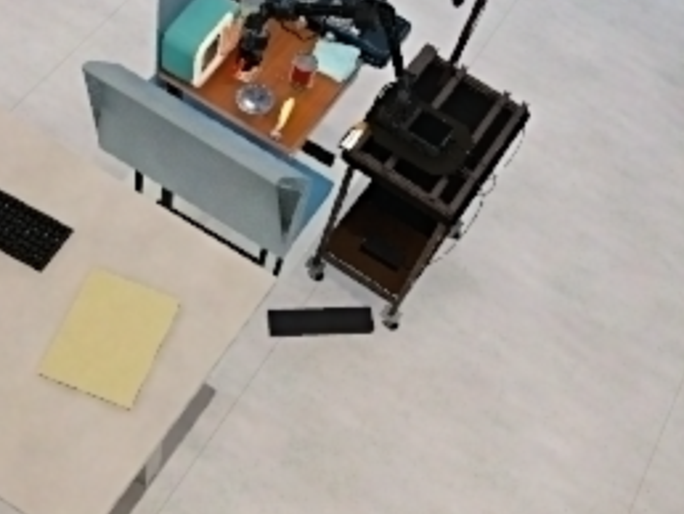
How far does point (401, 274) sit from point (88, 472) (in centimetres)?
132.5

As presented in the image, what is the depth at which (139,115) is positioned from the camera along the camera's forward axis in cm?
227.4

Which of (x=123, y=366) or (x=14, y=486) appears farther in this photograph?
(x=123, y=366)

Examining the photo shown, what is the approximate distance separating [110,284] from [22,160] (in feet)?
1.29

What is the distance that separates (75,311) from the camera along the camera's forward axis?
6.259ft

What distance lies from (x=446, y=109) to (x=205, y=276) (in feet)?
3.00

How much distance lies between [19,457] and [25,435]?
45 millimetres

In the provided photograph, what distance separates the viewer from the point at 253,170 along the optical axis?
2106mm

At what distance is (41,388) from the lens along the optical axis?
1.81 m

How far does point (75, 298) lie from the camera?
6.337 feet

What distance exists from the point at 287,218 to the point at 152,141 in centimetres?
41.9

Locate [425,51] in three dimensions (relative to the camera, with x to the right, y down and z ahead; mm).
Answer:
(233, -577, 2583)

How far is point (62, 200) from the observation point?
2.05 metres

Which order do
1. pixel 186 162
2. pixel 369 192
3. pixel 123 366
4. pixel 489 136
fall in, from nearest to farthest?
pixel 123 366 < pixel 186 162 < pixel 489 136 < pixel 369 192

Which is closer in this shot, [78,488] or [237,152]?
[78,488]

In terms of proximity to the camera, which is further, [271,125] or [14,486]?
[271,125]

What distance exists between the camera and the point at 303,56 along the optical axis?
7.775 ft

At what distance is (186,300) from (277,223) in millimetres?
421

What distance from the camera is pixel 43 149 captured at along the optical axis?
2109mm

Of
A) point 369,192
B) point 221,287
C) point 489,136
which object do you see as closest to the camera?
point 221,287

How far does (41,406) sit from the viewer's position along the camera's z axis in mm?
1790

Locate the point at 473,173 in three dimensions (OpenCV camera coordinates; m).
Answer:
(0.344, -0.218, 2.393)

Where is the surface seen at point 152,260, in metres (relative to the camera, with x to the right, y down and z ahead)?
(-0.434, 0.009, 2.019)
